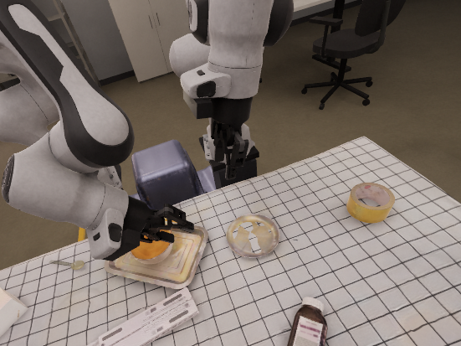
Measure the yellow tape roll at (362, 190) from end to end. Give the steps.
True span ≈ 10.7 cm
Edges: (364, 221), (377, 183)
Span in the image = sqrt((377 - 364)^2 + (221 - 183)^2) = 40 px
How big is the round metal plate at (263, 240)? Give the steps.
True span ≈ 14.0 cm
Edges: (226, 235), (280, 235)
Span in the image = 280 - 226 = 54 px
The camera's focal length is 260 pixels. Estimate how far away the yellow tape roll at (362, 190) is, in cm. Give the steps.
Distance from the camera = focal length * true span / span in the image = 260 * 10.7 / 40 = 69.5 cm
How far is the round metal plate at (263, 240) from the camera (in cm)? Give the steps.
Distance from the camera = focal length * true span / span in the image = 260 * 14.0 / 54 = 67.4 cm
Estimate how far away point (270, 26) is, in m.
0.434
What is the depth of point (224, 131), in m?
0.479
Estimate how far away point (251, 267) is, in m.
0.619
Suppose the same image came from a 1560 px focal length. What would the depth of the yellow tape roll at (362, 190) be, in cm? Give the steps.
Distance from the camera = focal length * true span / span in the image = 1560 * 10.7 / 40 = 417.3 cm
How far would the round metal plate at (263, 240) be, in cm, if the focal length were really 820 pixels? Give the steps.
Distance from the camera = focal length * true span / span in the image = 820 * 14.0 / 54 = 212.6 cm
